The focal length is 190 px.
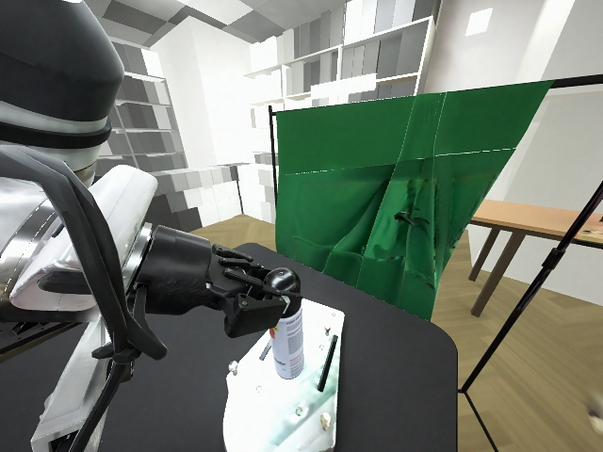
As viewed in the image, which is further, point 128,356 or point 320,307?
point 320,307

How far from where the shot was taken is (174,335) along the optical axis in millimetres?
398

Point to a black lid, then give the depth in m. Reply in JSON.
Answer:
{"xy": [290, 284], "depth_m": 0.237}

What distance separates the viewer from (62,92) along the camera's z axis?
111 millimetres

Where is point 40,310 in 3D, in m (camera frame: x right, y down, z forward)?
(-0.150, 0.049, 0.107)

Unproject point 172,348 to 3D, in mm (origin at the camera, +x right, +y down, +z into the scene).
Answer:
(-259, 248, 373)

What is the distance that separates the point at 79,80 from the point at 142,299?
14.0 centimetres

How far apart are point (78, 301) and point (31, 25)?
0.145 meters

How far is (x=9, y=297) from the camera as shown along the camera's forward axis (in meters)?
0.095

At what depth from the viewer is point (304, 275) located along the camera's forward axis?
572mm

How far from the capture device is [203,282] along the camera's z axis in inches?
6.29

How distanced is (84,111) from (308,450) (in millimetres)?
413

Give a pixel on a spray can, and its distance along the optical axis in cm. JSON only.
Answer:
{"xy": [294, 363], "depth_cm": 28.8}

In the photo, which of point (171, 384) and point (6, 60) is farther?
point (171, 384)

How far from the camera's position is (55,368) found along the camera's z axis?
0.342 metres

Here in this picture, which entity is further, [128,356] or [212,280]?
[212,280]

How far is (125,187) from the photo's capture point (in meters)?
0.102

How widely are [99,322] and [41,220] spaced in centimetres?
8.3

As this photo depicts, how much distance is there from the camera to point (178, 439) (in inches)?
10.24
